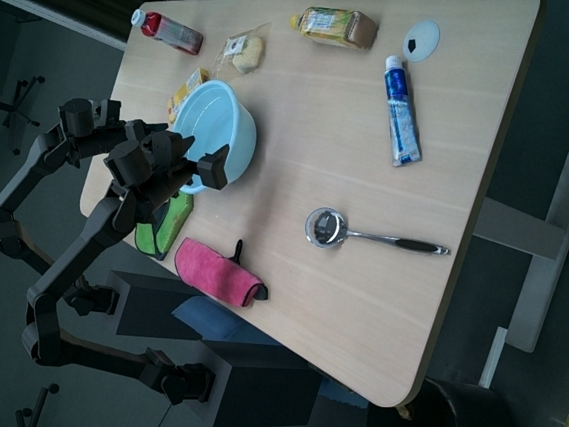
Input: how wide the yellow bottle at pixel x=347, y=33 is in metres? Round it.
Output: In reality, the yellow bottle at pixel x=347, y=33 is 0.07 meters wide.
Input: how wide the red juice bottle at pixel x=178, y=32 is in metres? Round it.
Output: In reality, the red juice bottle at pixel x=178, y=32 is 0.06 meters wide.
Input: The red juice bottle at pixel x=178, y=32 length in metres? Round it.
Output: Along its longest axis, the red juice bottle at pixel x=178, y=32 measures 0.16 meters.
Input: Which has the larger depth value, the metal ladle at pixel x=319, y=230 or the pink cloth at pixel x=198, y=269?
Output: Of the metal ladle at pixel x=319, y=230 and the pink cloth at pixel x=198, y=269, the camera is farther from the pink cloth.
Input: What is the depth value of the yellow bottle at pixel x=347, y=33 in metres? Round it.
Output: Measured from the camera, the yellow bottle at pixel x=347, y=33 is 1.11 meters away.
